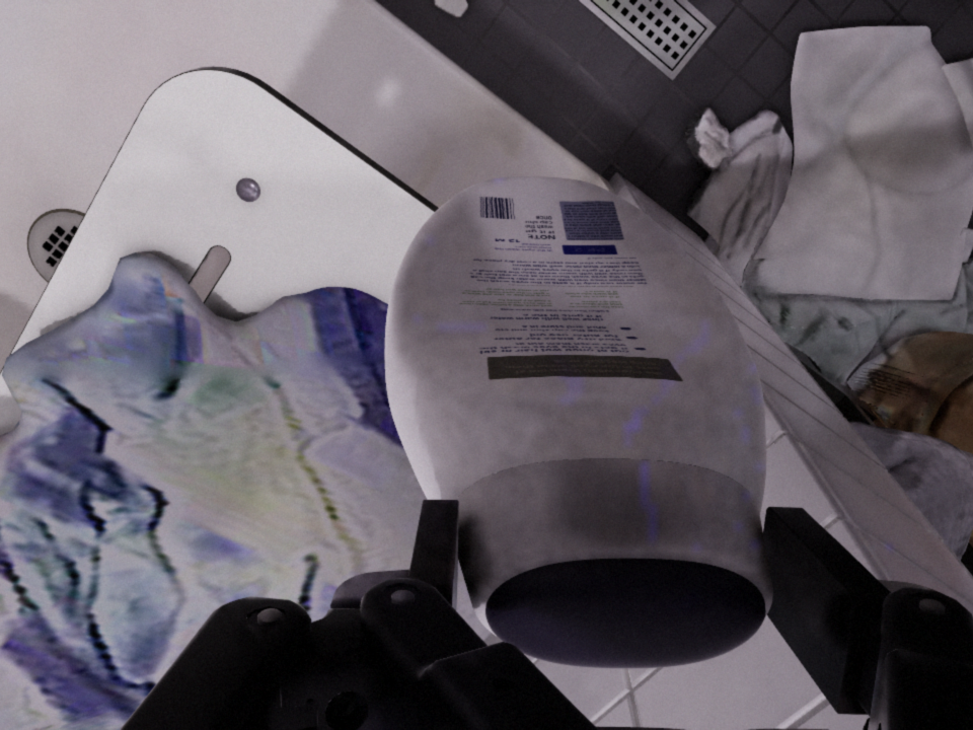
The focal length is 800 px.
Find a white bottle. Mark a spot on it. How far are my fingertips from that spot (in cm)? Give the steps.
Where the fingertips would meet: pixel (604, 539), depth: about 16.9 cm
White bottle: pixel (515, 364), depth: about 19.8 cm
Ahead = object depth - fingertip depth = 19.8 - 16.9 = 2.9 cm
Right of the fingertips: about -1.8 cm
Down from the fingertips: about -3.7 cm
Distance = sqrt(ahead^2 + right^2 + down^2) = sqrt(2.9^2 + (-1.8)^2 + (-3.7)^2) = 5.0 cm
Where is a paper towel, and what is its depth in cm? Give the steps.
Position in the image: (870, 231)
Edge pixels: (856, 298), (911, 26)
Size in the image = sqrt((911 - 856)^2 + (298 - 26)^2) = 278 px
Physical size: about 30.7 cm
Depth = focal length * physical size / size in the image = 800 * 30.7 / 278 = 88.3 cm
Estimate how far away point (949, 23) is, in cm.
89.9
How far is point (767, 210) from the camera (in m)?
0.94
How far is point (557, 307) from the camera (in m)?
0.25
